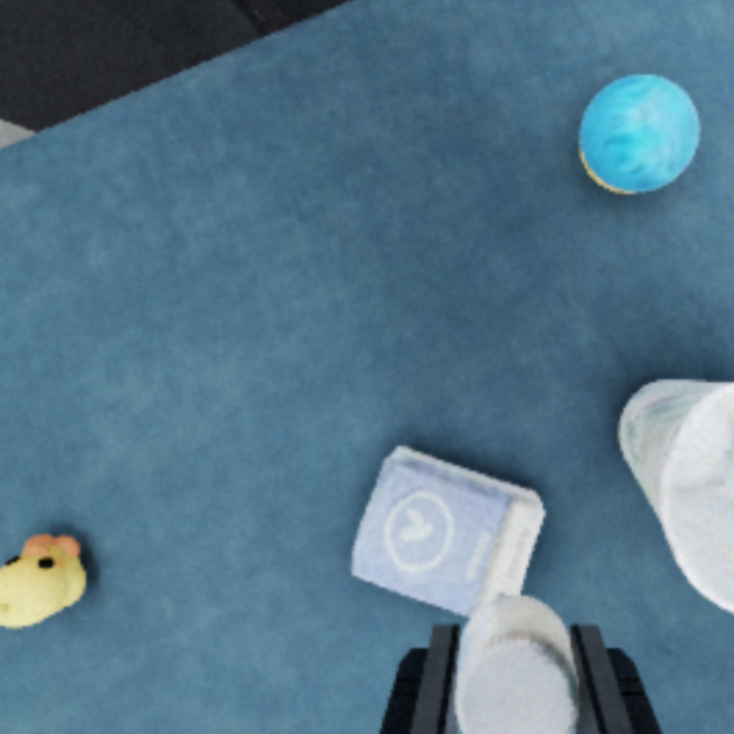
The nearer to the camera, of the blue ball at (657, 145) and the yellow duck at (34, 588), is the blue ball.
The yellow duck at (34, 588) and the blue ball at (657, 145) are 323 mm apart.
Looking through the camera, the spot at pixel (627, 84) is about 171 mm away.
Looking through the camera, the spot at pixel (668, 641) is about 250 mm away.
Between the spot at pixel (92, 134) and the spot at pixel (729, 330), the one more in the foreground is the spot at pixel (729, 330).
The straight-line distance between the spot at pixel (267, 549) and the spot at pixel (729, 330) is 248 mm.
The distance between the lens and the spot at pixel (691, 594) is 244 mm.
